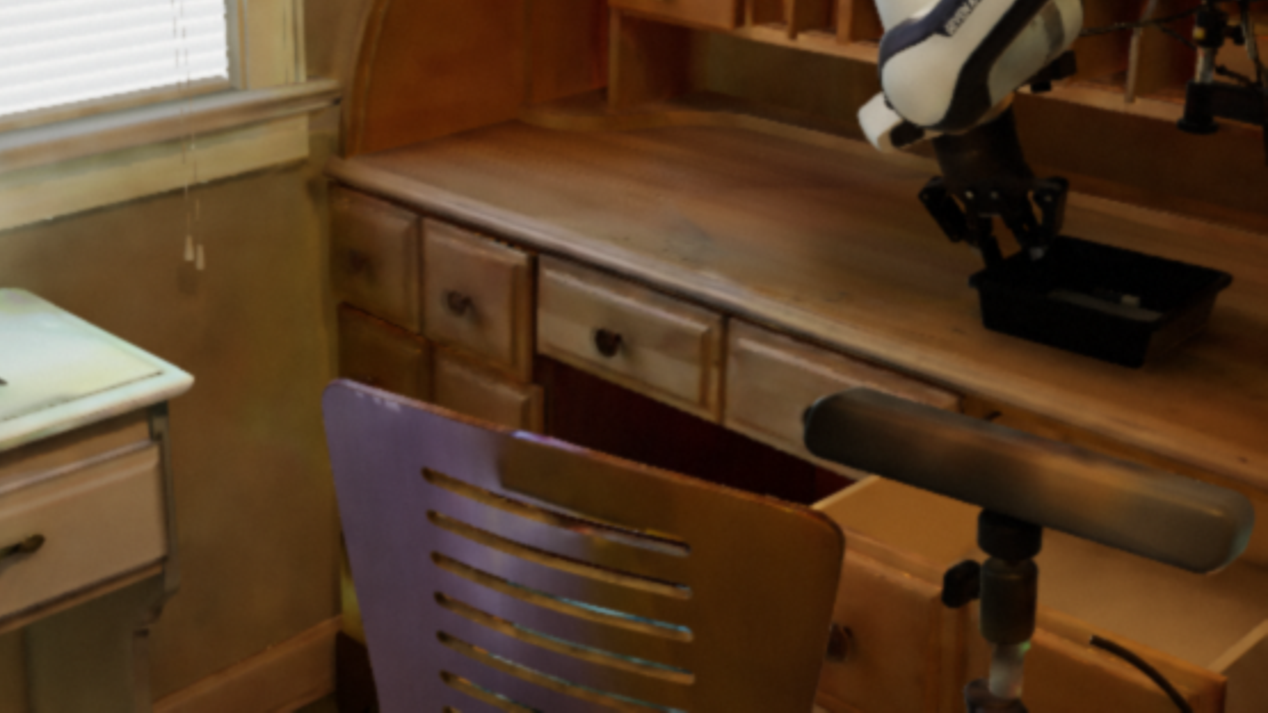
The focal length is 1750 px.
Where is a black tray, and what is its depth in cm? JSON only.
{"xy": [1068, 323], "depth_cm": 148.9}
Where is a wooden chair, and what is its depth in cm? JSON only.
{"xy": [768, 577], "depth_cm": 118.1}
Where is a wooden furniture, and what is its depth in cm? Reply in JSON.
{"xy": [382, 250], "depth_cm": 204.8}
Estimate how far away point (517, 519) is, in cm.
124.7
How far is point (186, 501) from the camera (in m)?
2.15
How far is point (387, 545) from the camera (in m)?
1.35
